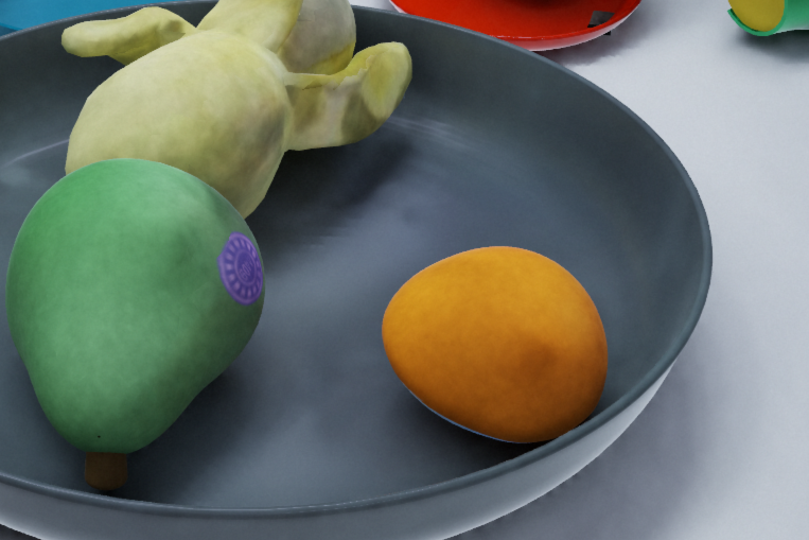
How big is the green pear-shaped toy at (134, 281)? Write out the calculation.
Actual size ~ 7.1 cm
Edge pixels: (35, 393), (216, 190)
Size in the image = sqrt((216 - 35)**2 + (393 - 190)**2) = 272 px
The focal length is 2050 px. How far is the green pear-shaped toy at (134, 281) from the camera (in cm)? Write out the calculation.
Distance from the camera = focal length * actual size / size in the image = 2050 * 7.1 / 272 = 53.5 cm
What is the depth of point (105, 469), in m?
0.497
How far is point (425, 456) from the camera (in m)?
0.519
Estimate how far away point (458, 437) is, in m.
0.525
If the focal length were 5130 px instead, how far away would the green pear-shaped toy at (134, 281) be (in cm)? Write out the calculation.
Distance from the camera = focal length * actual size / size in the image = 5130 * 7.1 / 272 = 133.9 cm
